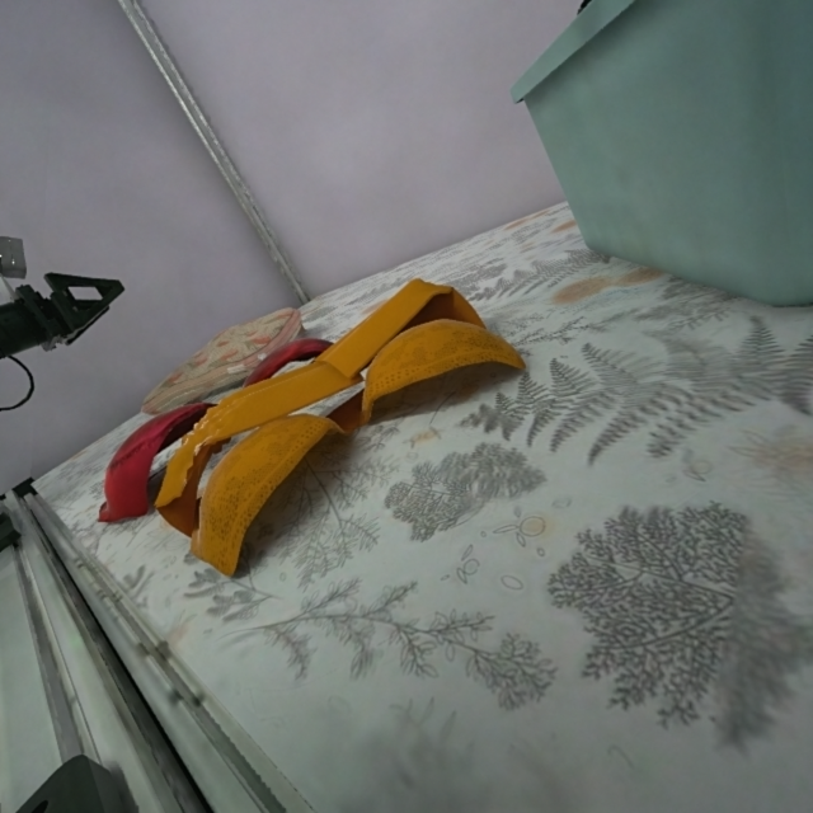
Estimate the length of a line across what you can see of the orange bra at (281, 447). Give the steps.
Real size ≈ 25.1 cm
Endpoints: (171, 525), (476, 311)
Size in the image = √((476 - 171)² + (525 - 311)²) = 373 px
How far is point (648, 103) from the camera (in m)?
0.19
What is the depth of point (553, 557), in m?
0.13
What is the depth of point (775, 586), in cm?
10.0
